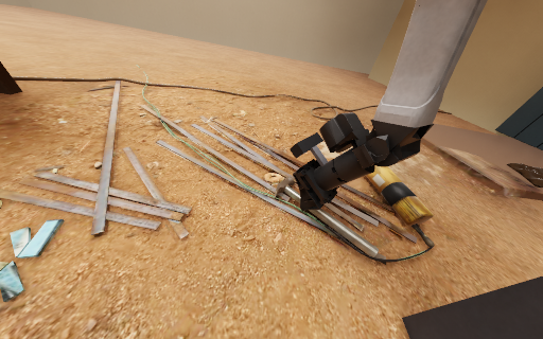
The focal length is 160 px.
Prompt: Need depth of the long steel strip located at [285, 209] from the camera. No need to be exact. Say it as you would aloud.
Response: forty-three centimetres

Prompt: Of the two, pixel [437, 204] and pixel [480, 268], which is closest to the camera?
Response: pixel [480, 268]

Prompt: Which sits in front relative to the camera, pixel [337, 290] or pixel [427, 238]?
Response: pixel [337, 290]

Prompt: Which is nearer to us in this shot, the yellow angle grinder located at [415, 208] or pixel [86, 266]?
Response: pixel [86, 266]

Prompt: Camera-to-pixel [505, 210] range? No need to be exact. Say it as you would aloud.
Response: fifty-eight centimetres

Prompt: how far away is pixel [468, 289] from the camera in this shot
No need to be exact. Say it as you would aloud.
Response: thirty-five centimetres

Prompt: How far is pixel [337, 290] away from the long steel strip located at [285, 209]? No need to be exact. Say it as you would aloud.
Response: nineteen centimetres

